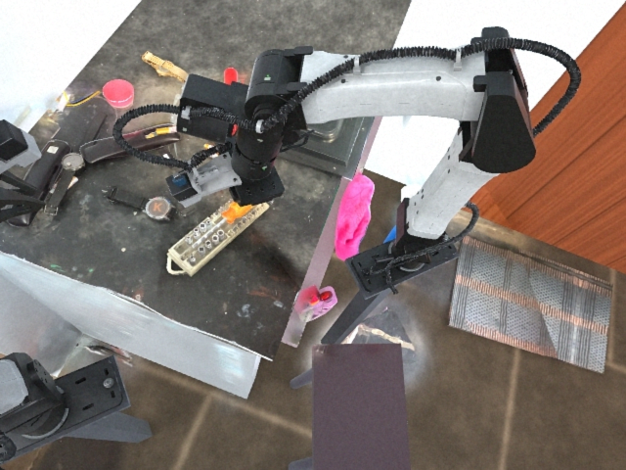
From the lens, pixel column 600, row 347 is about one hundred sixty-six centimetres away.
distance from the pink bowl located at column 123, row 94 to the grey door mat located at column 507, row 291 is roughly one hundred forty-five centimetres
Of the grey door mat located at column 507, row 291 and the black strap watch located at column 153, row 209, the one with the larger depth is the grey door mat.
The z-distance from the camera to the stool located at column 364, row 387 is one hundred two centimetres.
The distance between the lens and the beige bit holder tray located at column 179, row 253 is seventy-eight centimetres.
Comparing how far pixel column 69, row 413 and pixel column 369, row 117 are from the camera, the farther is pixel column 369, row 117.
